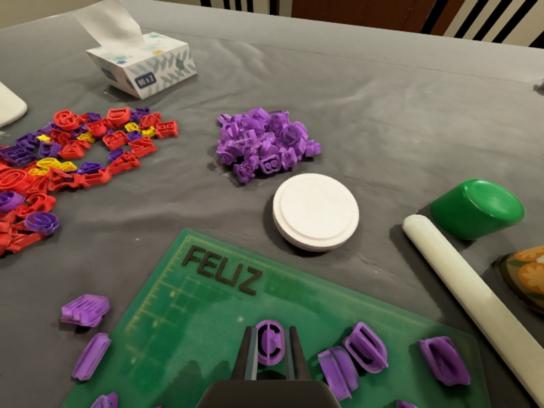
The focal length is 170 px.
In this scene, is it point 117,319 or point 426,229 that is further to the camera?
point 426,229

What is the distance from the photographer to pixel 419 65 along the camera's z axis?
0.45m

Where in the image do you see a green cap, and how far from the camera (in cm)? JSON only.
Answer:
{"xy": [474, 207], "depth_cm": 17.4}

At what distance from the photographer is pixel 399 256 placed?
0.622 feet

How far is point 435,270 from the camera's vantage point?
17.3cm

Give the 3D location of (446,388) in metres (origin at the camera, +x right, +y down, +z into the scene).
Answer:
(0.136, 0.143, 0.134)

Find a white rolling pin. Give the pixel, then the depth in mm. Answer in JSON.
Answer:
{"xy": [419, 228], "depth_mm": 182}

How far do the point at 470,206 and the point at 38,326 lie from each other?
1.399ft

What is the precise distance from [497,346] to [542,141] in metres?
0.39

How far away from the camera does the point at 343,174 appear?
25.1 centimetres

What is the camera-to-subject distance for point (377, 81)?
1.322 ft

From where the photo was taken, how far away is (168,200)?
8.85 inches

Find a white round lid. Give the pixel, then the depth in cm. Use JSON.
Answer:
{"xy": [297, 217], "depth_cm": 19.3}

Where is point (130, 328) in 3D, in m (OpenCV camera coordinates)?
(-0.125, 0.110, 0.152)

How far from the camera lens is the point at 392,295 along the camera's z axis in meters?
0.17

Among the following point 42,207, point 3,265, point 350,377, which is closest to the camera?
point 350,377

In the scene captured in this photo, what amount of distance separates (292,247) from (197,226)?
115mm

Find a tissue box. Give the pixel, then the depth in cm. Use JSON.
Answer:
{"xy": [149, 73], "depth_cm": 33.9}

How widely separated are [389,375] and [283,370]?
0.278 feet

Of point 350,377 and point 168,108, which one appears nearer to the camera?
point 350,377

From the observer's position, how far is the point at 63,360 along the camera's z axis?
142mm
